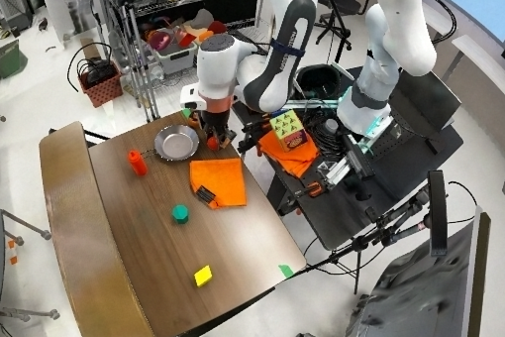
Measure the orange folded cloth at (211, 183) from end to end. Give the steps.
True span ≈ 14.1 cm
Opposite edges: (192, 185), (243, 182)
Span in the image = √((243 - 192)² + (185 - 182)²) = 51 px
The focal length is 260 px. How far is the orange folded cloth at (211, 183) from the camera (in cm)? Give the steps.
Distance = focal length · true span / span in the image = 260 · 14.1 / 51 = 71.9 cm
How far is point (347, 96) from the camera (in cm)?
74.9
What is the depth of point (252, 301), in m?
0.97
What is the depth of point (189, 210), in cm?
69.8
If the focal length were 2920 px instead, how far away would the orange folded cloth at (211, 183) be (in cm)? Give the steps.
Distance = focal length · true span / span in the image = 2920 · 14.1 / 51 = 807.3 cm
